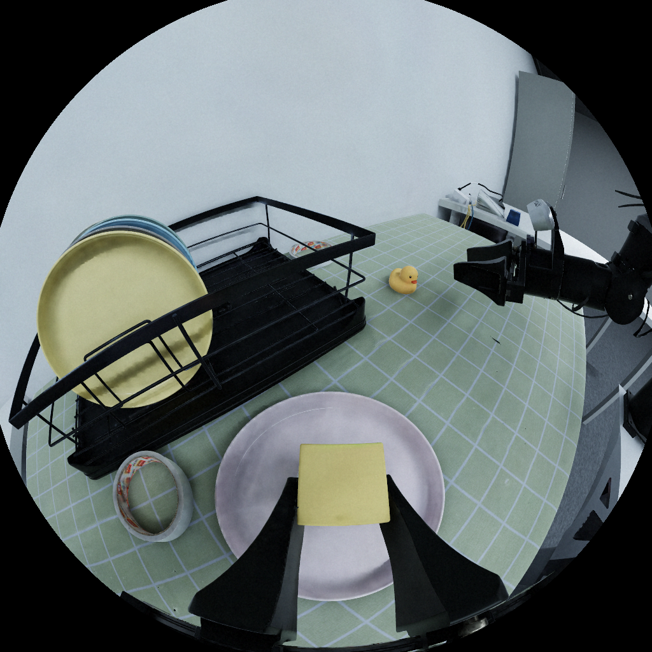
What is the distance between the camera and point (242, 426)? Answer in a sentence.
Point (242, 426) is at a depth of 0.206 m.
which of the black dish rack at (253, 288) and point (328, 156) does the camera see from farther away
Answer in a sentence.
Between the black dish rack at (253, 288) and point (328, 156), the one lying at greater depth is point (328, 156).
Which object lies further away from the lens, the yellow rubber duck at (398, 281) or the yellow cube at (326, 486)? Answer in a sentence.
Of the yellow rubber duck at (398, 281) and the yellow cube at (326, 486), the one farther from the camera is the yellow rubber duck.
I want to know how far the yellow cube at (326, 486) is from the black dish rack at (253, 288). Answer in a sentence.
In the real scene, the yellow cube at (326, 486) and the black dish rack at (253, 288) are separated by 0.138 m, point to point.
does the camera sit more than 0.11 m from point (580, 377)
yep
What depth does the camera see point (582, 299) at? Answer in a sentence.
Looking through the camera, point (582, 299) is about 0.146 m away.
